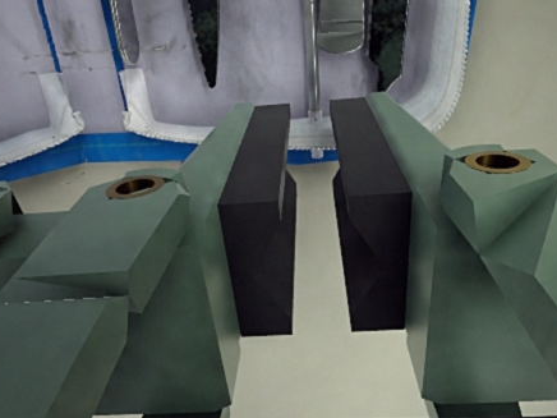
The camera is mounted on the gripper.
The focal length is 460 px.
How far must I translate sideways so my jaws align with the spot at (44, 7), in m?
Should be 0.062 m left.

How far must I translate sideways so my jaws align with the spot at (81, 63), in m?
Should be 0.055 m left.

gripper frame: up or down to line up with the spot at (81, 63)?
Move the gripper up.

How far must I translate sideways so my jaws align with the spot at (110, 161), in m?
Should be 0.054 m left.

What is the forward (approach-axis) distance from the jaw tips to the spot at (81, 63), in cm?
About 1.7 cm.

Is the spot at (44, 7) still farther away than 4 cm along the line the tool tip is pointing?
No

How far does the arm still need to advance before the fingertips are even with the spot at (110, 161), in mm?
18 mm from the fingertips.

